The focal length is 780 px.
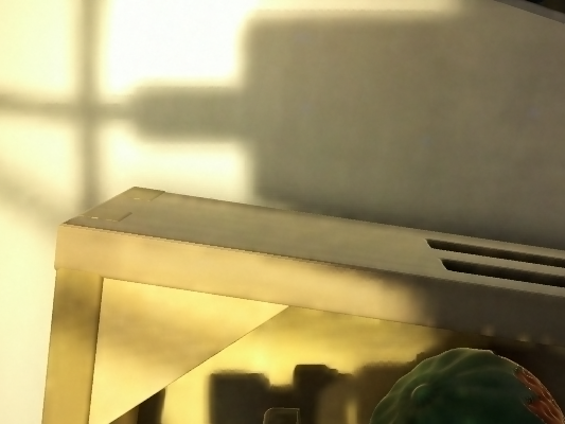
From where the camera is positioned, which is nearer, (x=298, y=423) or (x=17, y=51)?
(x=298, y=423)

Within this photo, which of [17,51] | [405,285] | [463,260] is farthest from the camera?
[17,51]

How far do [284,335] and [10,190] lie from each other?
75 mm

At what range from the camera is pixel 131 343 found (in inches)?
5.41

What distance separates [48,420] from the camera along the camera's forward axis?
0.140 m

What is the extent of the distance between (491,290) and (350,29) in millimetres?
75

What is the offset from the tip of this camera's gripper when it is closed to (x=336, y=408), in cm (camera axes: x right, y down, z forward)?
(-2.5, 0.0, 2.6)

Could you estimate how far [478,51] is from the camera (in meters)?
0.178

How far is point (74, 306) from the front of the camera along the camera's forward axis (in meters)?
0.136

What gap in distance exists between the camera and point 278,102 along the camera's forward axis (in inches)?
7.17

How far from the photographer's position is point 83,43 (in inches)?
7.16

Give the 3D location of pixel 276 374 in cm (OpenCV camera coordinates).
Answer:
(-0.2, 3.9, 18.7)

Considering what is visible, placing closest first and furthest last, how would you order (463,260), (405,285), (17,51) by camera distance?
1. (405,285)
2. (463,260)
3. (17,51)

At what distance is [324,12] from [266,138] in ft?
0.104

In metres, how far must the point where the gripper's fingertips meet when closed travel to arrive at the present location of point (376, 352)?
0.031

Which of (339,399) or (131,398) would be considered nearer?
(131,398)

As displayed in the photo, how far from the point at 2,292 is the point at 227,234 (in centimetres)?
7.7

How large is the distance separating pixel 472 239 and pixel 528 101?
0.112 ft

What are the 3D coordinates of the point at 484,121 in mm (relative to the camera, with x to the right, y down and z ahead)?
(47, -21, 181)

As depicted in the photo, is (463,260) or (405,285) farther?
(463,260)

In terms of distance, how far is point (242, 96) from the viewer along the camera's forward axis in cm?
18.2

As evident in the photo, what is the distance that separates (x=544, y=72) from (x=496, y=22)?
1.6 centimetres

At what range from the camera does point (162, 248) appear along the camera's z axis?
13.4 cm

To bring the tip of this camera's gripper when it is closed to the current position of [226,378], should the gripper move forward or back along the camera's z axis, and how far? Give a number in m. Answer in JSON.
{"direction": "forward", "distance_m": 0.026}

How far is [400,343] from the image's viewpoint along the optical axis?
0.606 ft

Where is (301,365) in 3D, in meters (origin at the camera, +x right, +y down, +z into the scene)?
(0.005, 0.037, 0.187)
